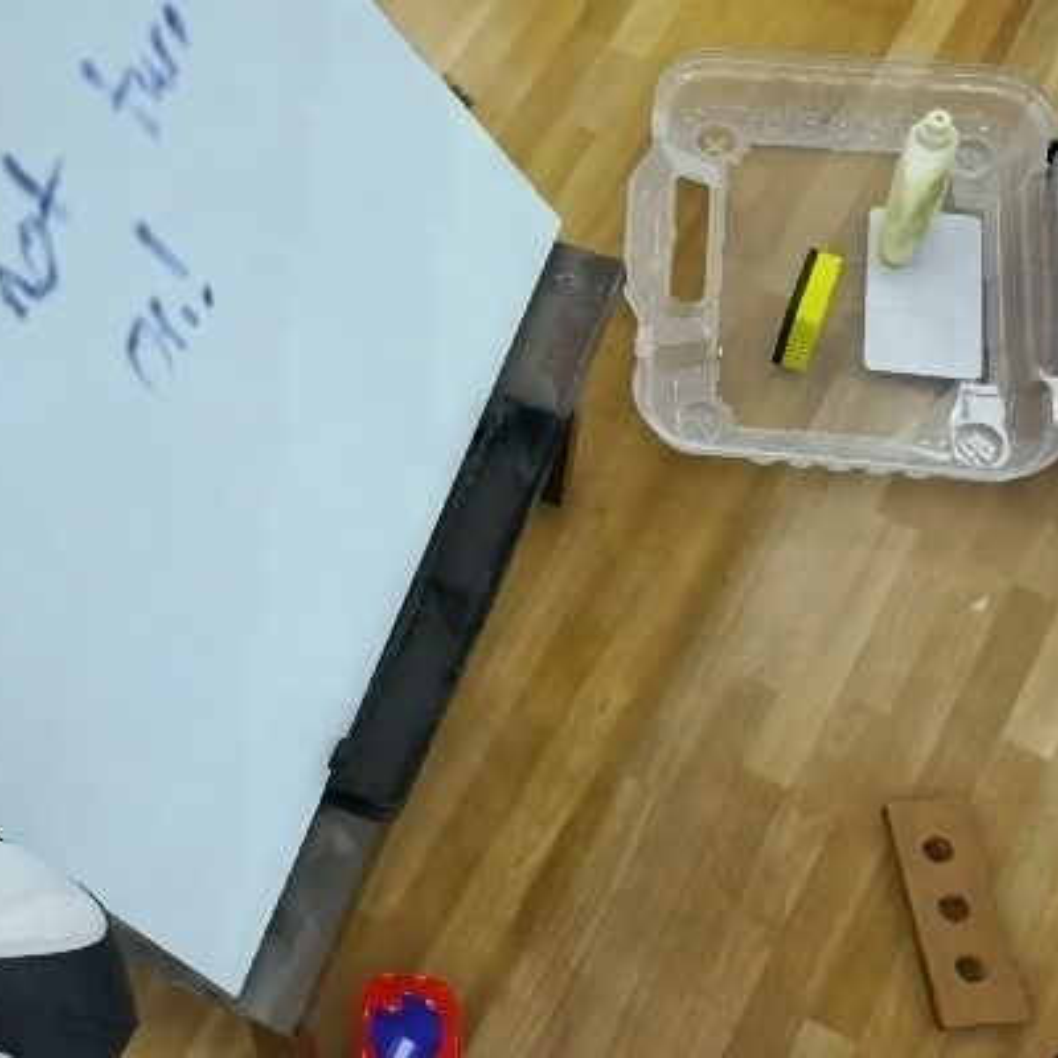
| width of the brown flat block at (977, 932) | 4.4cm |
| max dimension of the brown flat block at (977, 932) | 11.6cm |
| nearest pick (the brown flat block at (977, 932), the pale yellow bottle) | the brown flat block |
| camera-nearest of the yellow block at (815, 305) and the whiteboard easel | the whiteboard easel |
